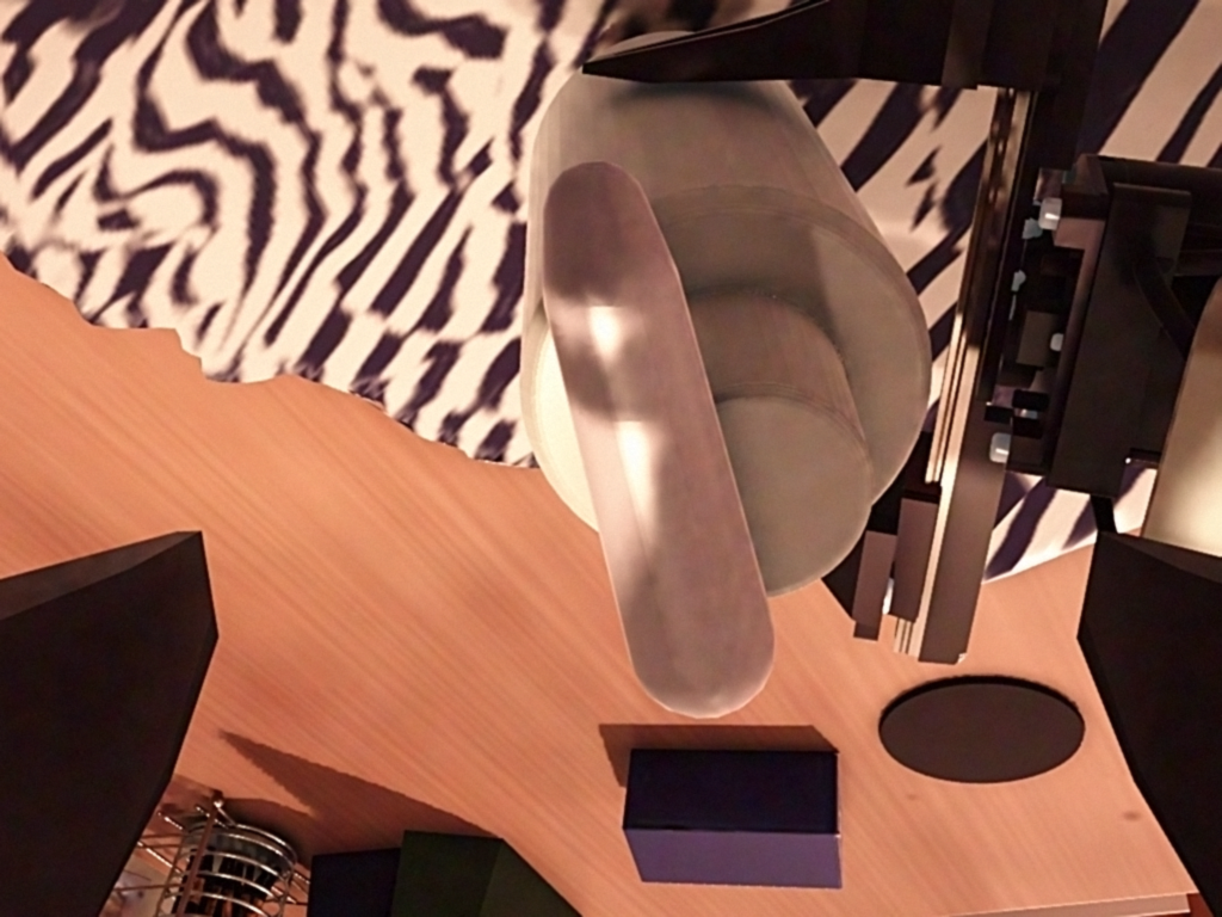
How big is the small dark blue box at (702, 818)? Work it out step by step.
Real size: about 10.6 cm
Edges: (622, 818), (842, 819)
Apparent size = sqrt((842 - 622)^2 + (819 - 818)^2) = 220 px
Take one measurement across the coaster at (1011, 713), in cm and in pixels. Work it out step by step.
Real size: about 9.3 cm
Edges: (878, 729), (1085, 729)
Apparent size = 1085 - 878 = 207 px
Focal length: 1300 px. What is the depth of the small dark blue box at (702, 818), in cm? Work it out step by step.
Depth = focal length * real size / apparent size = 1300 * 10.6 / 220 = 62.6 cm
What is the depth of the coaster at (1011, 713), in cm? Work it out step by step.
Depth = focal length * real size / apparent size = 1300 * 9.3 / 207 = 58.4 cm
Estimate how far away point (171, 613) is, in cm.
9.6
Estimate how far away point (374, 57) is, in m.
0.36
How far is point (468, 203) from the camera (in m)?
0.39
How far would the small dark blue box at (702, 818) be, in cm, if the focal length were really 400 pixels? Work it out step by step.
Depth = focal length * real size / apparent size = 400 * 10.6 / 220 = 19.3 cm
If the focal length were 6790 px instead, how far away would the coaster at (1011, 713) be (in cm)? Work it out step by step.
Depth = focal length * real size / apparent size = 6790 * 9.3 / 207 = 305.1 cm
